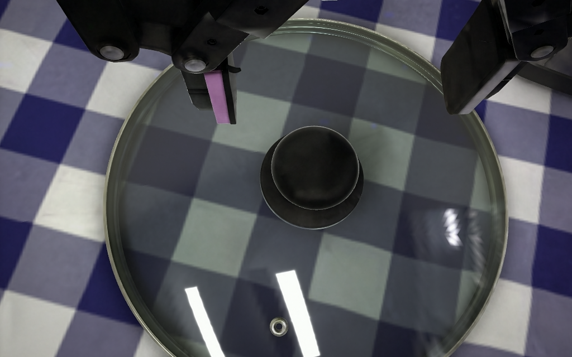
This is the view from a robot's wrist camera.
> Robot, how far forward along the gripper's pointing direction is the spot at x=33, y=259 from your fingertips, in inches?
About 4.8 in.
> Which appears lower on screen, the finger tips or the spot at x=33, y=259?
The spot at x=33, y=259.
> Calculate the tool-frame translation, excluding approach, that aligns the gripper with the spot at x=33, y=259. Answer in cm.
Left 16.5 cm / down 4.1 cm.
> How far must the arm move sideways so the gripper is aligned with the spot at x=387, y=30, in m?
Right 0.059 m.
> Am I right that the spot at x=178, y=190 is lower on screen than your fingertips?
Yes.
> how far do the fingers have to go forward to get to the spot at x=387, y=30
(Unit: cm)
About 12.3 cm.
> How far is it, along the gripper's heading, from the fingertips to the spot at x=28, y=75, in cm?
About 12.2 cm.
